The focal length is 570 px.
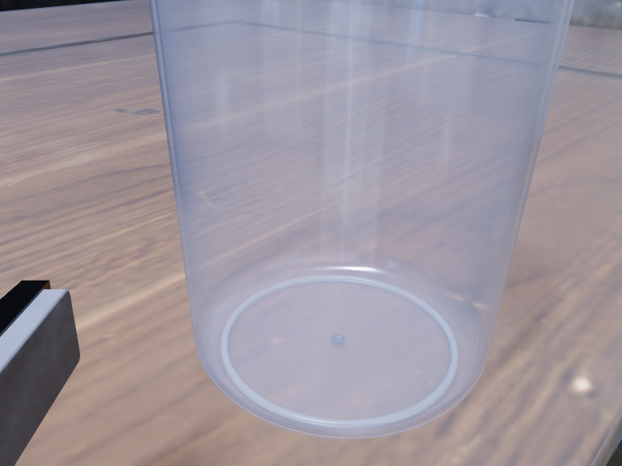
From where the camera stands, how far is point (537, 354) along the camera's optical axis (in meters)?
0.136

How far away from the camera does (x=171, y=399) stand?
120 mm

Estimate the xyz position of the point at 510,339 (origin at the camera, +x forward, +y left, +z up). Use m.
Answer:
(0.141, -0.049, -0.026)

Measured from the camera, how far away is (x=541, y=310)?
0.152 m

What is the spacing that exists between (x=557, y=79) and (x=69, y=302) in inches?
15.30

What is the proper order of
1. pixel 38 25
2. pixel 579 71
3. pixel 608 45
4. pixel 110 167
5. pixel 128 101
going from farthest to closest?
pixel 38 25 → pixel 608 45 → pixel 579 71 → pixel 128 101 → pixel 110 167

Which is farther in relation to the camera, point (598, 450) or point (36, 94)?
point (36, 94)

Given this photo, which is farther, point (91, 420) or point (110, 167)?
point (110, 167)

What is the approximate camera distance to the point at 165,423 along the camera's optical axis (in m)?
0.114

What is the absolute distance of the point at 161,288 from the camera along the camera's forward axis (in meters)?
0.158

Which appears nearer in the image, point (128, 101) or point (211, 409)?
point (211, 409)

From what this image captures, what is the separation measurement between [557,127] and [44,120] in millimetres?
264

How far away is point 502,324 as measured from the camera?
14.6cm

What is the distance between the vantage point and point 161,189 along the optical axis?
0.218 meters

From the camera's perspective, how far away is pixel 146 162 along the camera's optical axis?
244 mm

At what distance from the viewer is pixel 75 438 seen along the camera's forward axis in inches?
4.34

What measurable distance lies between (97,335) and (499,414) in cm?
9.5

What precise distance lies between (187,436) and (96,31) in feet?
1.746

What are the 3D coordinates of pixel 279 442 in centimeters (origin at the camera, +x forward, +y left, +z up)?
(11.1, 0.6, -4.1)

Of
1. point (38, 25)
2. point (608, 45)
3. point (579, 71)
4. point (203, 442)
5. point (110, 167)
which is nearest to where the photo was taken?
point (203, 442)

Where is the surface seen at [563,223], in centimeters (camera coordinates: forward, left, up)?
(19.8, -8.6, 0.3)

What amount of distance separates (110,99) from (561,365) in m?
0.288

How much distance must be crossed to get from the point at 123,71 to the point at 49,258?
0.262m
